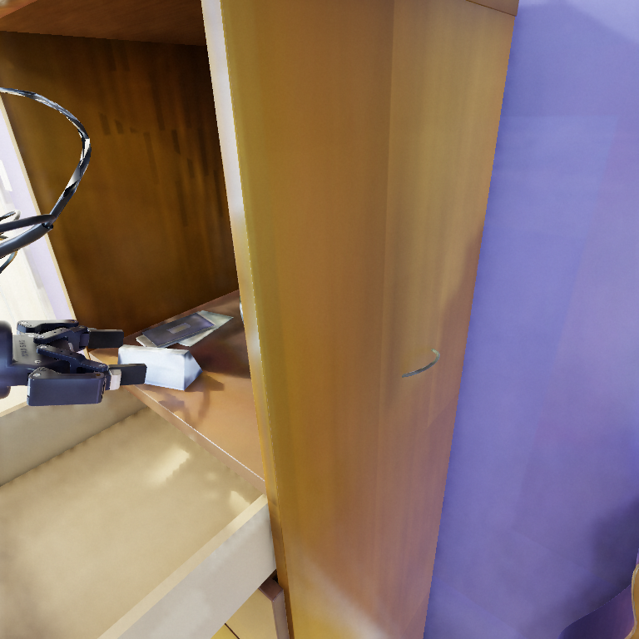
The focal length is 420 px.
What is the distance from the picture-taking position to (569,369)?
0.554 m

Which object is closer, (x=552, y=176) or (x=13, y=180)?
(x=552, y=176)

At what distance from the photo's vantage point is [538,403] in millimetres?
601

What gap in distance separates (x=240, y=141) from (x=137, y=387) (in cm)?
34.5

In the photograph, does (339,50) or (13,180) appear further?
(13,180)

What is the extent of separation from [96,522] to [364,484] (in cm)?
29.1

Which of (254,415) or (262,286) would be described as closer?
(262,286)

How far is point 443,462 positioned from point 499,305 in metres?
0.284

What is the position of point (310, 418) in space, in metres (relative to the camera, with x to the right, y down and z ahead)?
(-0.007, 0.081, 0.345)

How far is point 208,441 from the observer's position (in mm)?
394

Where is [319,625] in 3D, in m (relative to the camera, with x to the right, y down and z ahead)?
(0.000, 0.351, 0.480)

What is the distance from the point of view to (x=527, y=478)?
66.0 cm

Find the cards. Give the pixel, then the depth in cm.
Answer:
[191, 325], 58.3 cm

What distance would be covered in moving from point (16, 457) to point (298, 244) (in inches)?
18.35

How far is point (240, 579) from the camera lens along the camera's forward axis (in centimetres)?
36.2

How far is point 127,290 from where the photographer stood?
563mm

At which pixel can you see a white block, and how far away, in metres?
(187,369), 0.463 metres

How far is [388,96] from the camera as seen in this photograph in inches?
12.04

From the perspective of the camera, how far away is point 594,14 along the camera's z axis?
0.410 meters
